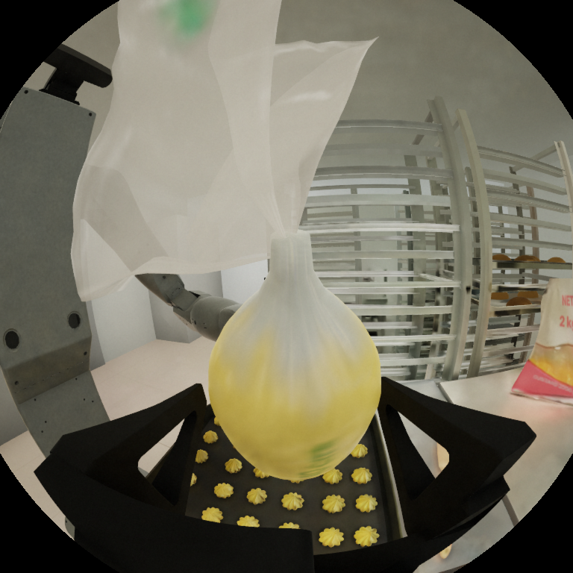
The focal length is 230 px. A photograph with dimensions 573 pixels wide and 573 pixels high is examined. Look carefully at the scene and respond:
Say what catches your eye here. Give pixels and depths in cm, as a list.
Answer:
- piping bag (183, 128): 2.9 cm
- metal tray rack (465, 244): 49.1 cm
- yellow dough flower (327, 539): 16.1 cm

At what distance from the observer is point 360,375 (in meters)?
0.06

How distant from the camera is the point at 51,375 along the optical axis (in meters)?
0.21

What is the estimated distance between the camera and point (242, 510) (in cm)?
22.6

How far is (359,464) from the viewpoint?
312 millimetres

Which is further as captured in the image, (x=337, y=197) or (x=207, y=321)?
(x=337, y=197)

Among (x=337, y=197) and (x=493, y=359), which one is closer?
(x=337, y=197)

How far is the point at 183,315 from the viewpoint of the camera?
0.56m

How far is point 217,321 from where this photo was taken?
427 mm

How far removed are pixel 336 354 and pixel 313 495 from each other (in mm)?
375

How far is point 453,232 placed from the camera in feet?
1.69

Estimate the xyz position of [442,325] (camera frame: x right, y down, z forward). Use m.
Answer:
(0.777, 0.195, 0.940)

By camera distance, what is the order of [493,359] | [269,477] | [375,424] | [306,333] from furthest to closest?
[493,359]
[375,424]
[269,477]
[306,333]

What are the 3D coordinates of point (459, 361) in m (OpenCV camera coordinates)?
(0.526, 0.227, 0.527)

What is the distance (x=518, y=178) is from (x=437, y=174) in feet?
1.26

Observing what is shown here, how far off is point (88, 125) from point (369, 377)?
0.52m

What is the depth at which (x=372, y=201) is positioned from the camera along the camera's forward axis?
0.58 meters

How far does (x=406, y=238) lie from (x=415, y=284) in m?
0.46
